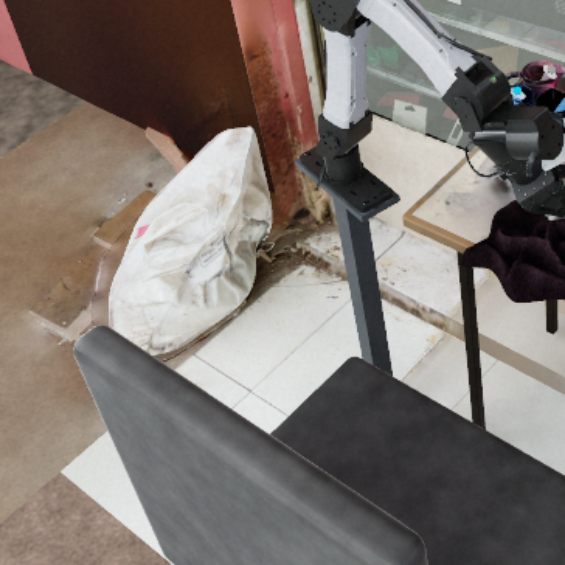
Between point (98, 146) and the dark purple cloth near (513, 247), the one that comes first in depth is the dark purple cloth near (513, 247).
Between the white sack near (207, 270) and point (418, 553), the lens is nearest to point (418, 553).
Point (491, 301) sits 2.45 metres from the camera.
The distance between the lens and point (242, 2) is 2.34 metres.
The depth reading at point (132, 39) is 2.99 metres.
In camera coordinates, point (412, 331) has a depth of 2.51 metres.
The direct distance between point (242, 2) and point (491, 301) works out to 0.88 metres.
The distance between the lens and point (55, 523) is 2.31 metres.
